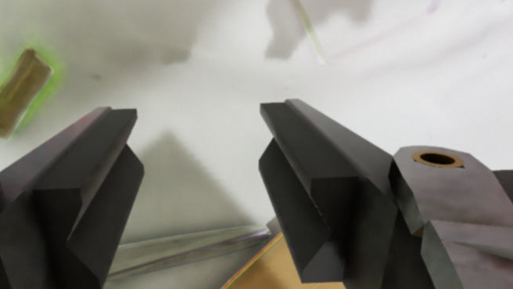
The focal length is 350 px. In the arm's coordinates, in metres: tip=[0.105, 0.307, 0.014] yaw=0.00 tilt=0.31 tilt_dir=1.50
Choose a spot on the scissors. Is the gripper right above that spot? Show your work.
Scissors: pixel (134, 253)
Going straight down, the gripper lands at: (199, 137)
Offset right in the image: about -0.036 m
Offset up in the image: about -0.058 m
Image right, in the arm's axes = (cos(yaw), sin(yaw)) = (cos(0.00), sin(0.00)) = (1.000, 0.000)
Image up, in the arm's axes = (-sin(yaw), cos(yaw)) = (0.000, 1.000)
Move = offset right * image right + offset up * image up = -0.036 * (1.000, 0.000) + (-0.058) * (0.000, 1.000) = (-0.036, -0.058) m
New position = tip + move = (0.105, 0.307) + (-0.036, -0.058) = (0.069, 0.249) m
Distance to move = sqrt((-0.036)^2 + (-0.058)^2) = 0.068 m
Lined up (within 0.02 m)? 0.068 >= 0.02, so no
